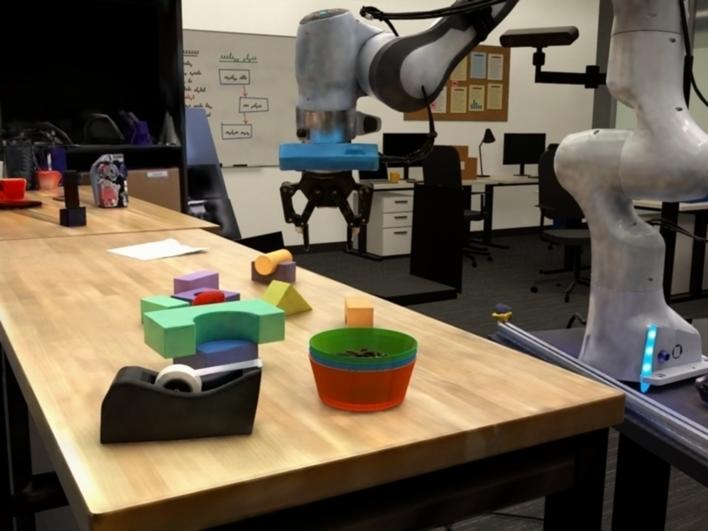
the black tape dispenser at <141, 395> distance to camera	0.727 meters
the green bowl at <358, 336> distance to camera	0.910 meters
the large green arch block at <268, 319> distance to camera	0.930 meters
pixel <315, 458> distance to camera	0.709 meters
pixel <218, 228> distance to camera	2.213 meters
the orange bowl at <344, 395> distance to camera	0.815 meters
the white paper sheet at <152, 250> distance from viewpoint	1.800 meters
range the orange bowl at <344, 395> to pixel <167, 337>	0.211 meters
